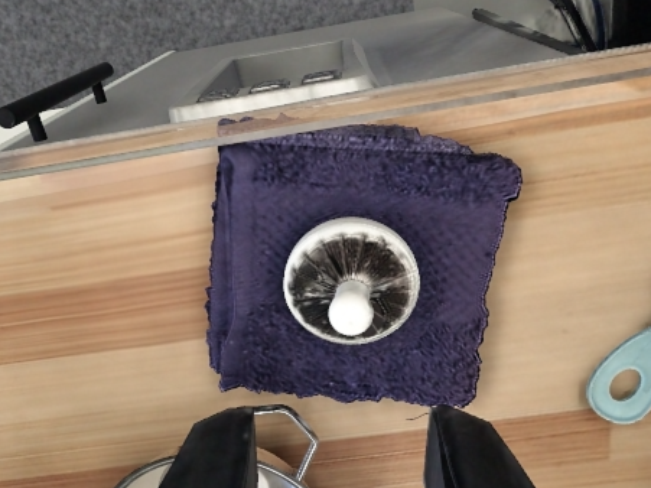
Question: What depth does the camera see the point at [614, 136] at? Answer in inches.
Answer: 8.4in

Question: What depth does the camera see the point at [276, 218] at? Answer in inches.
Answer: 8.4in

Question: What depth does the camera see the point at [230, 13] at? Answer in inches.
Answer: 30.0in

